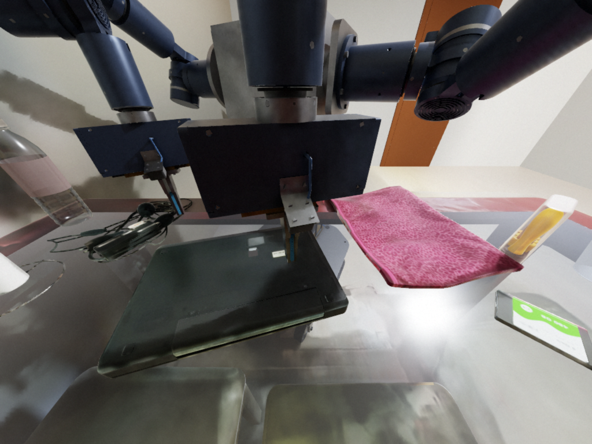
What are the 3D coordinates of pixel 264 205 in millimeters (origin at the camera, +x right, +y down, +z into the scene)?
(-30, -16, 169)

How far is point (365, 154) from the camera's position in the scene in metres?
0.170

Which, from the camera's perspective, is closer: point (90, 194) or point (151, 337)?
point (151, 337)

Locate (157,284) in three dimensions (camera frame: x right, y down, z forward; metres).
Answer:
(-0.234, 0.105, 0.302)

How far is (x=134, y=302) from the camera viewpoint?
0.276 meters

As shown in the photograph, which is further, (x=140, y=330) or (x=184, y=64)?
(x=184, y=64)

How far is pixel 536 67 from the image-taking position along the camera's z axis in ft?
0.688

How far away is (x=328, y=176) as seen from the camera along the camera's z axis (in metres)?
0.172

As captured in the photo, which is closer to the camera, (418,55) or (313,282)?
(313,282)

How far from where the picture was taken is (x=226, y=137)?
129mm

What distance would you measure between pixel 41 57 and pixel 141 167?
2.167ft

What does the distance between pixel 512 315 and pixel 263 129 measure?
0.457m

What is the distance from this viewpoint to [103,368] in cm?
21.3

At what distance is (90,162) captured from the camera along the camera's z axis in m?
0.656

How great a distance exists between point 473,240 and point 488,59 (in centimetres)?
33.3

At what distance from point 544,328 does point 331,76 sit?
1.866 ft

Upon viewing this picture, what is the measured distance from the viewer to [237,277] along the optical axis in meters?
0.313
